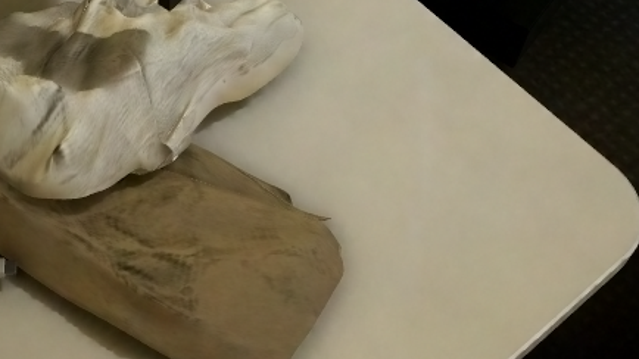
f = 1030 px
Query: From where this photo was taken, how far away is the spot at (305, 228)?
Result: 22.1 inches
Query: What's the camera's distance to the spot at (332, 320)?
Result: 22.0 inches
Query: How far does the camera sit from the spot at (230, 86)?
Result: 23.0 inches
Query: Camera distance of the spot at (245, 86)?
Result: 23.6 inches
Query: What's the z-distance of the spot at (620, 71) from the camera?
Result: 70.4 inches
Query: nearer the camera? the spot at (343, 44) or the spot at (382, 342)
Result: the spot at (382, 342)
